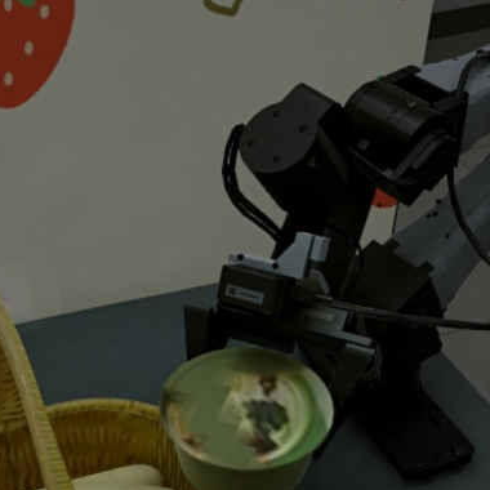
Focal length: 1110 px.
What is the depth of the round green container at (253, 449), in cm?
74.9
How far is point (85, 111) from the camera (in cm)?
100.5
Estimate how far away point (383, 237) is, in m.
1.243
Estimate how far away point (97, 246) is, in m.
1.101
